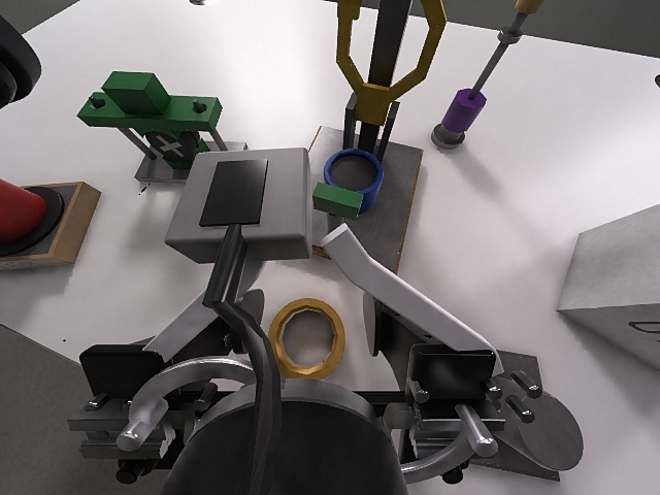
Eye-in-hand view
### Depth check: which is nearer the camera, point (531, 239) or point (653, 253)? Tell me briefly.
Point (653, 253).

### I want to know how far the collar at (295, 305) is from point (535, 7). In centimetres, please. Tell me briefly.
Best guess: 33.5 cm.

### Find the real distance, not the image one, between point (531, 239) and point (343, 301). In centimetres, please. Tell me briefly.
Estimated: 24.1 cm.

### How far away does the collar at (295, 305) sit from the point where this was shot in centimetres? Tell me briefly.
About 19.3 cm.

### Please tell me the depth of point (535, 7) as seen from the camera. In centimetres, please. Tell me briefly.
Looks like 17.1 cm.

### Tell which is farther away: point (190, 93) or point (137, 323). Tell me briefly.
Point (190, 93), it's more distant.

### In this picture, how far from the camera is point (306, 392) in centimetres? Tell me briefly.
4.7 cm or so.

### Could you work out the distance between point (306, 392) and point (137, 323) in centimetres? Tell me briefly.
25.9 cm

